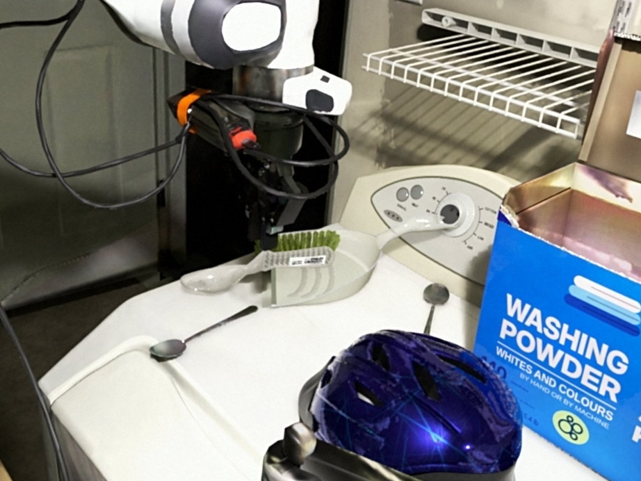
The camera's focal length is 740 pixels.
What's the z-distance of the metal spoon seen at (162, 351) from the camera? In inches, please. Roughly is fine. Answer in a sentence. The metal spoon seen at (162, 351) is at a depth of 38 inches.
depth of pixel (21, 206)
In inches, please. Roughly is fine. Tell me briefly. In camera coordinates, pixel (21, 206) has a depth of 84 inches.
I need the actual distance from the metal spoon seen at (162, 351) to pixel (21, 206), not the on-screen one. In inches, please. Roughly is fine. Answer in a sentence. The vector from the metal spoon seen at (162, 351) to pixel (21, 206) has a length of 54 inches.
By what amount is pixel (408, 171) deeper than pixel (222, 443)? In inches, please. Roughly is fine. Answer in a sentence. Behind pixel (222, 443), at a greater camera distance, sits pixel (408, 171), by 13 inches.
